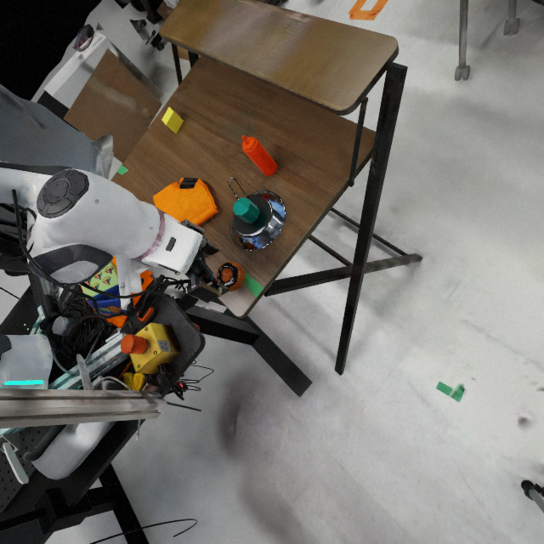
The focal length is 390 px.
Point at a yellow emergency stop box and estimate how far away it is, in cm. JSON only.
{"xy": [150, 358], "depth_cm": 76.6}
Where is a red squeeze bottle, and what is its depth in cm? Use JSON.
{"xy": [264, 165], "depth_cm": 80.1}
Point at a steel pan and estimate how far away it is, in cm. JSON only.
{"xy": [269, 222], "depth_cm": 77.3}
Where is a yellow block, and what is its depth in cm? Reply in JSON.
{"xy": [172, 121], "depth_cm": 99.9}
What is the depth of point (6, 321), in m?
1.135
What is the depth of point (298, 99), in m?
0.858
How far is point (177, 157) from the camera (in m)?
0.995
